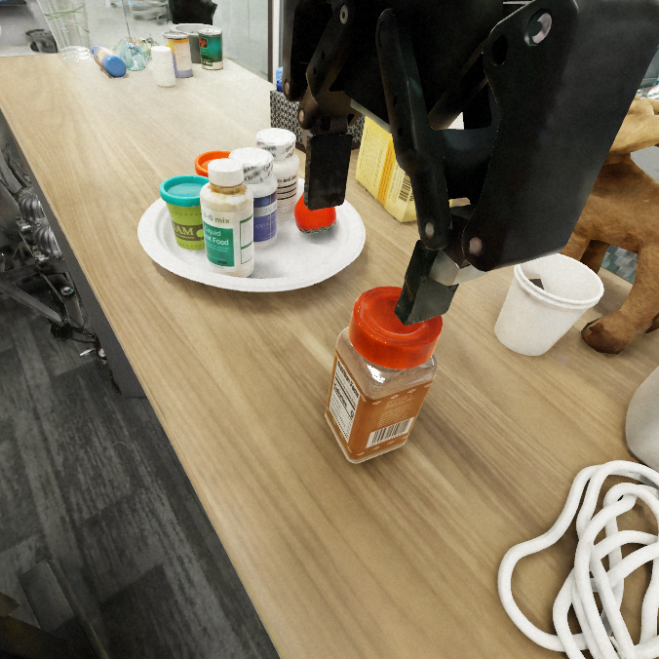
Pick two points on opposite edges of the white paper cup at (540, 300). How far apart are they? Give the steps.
True size ≈ 6.0 cm
Endpoints: (513, 272), (568, 329)
Size in the image = √((568 - 513)² + (329 - 272)²) = 79 px
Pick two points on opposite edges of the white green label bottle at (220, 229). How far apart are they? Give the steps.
True size ≈ 4.0 cm
Endpoints: (203, 229), (253, 229)
Size in the image = 253 - 203 = 50 px
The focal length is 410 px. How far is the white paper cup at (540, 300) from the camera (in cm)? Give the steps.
Distance = focal length × true size / size in the image = 410 × 6.0 / 79 = 31.1 cm
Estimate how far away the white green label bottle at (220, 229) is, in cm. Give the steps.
Distance = focal length × true size / size in the image = 410 × 4.0 / 50 = 32.8 cm
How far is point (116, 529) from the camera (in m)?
1.208
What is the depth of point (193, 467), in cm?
24.9
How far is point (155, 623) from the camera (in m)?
1.060
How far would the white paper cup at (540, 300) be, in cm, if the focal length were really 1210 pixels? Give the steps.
Distance = focal length × true size / size in the image = 1210 × 6.0 / 79 = 91.9 cm
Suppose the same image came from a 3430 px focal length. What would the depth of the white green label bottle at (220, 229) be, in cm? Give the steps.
Distance = focal length × true size / size in the image = 3430 × 4.0 / 50 = 274.4 cm
